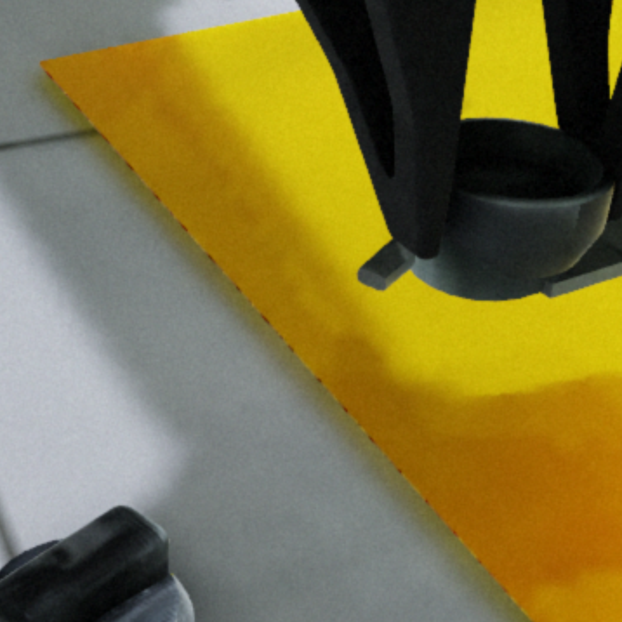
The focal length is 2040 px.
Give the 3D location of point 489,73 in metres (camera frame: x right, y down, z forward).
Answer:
(0.050, -0.066, 0.566)

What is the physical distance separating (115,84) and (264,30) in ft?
0.17

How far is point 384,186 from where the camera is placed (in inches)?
14.49

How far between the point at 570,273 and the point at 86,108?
0.20 meters

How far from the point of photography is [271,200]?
509 millimetres

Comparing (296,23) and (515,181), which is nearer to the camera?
(515,181)

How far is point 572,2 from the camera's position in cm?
37.9

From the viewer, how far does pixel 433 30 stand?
1.071ft

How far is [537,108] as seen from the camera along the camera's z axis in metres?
0.55

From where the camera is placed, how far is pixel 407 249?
0.37 metres

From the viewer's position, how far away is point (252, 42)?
576mm

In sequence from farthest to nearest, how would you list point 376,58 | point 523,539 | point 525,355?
point 525,355 > point 523,539 > point 376,58

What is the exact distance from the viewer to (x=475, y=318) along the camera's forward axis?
1.548 ft

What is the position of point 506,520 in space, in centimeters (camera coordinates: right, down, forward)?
(4.0, 4.3, 41.6)

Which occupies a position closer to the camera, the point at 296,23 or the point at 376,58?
the point at 376,58

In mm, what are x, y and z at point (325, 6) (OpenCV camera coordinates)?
(3, -54, 361)

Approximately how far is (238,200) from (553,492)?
0.13m

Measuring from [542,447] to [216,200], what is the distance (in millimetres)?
118

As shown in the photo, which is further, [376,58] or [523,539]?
[523,539]

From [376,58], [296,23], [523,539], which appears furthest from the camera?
[296,23]

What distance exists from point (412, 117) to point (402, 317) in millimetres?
135

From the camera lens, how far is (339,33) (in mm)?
362

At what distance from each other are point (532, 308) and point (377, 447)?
2.50 inches
